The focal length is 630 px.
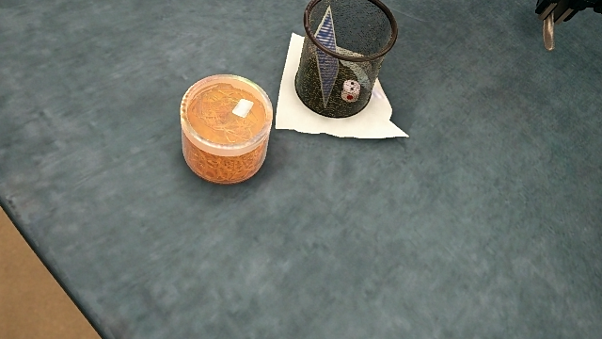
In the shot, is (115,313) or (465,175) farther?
(465,175)

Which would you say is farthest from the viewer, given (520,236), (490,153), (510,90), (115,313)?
(510,90)

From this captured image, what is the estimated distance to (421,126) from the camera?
66.0cm

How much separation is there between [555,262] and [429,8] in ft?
1.084

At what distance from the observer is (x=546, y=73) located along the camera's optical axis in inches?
28.45

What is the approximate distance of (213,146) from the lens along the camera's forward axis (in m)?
0.537

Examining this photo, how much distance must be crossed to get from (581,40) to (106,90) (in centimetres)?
55.1

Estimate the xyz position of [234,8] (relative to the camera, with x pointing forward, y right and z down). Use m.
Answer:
(0.709, -0.074, -0.181)

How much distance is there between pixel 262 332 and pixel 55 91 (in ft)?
1.022

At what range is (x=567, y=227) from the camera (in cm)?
62.1

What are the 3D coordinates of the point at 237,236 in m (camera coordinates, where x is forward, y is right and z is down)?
(0.568, -0.057, 0.060)

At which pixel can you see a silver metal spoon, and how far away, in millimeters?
[547, 43], 627 millimeters

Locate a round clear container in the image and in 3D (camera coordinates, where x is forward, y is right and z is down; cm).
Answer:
(203,165), at (56.9, -8.7, -0.4)

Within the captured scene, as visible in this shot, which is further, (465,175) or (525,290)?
(465,175)

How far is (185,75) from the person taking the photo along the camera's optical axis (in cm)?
65.2

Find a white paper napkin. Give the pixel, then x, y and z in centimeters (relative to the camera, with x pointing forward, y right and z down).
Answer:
(380, 113), at (65.4, 8.2, -5.8)

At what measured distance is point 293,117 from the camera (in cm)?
64.0

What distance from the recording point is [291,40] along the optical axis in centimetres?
69.2

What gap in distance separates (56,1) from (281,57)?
0.815 feet

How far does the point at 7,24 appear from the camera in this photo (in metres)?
0.655
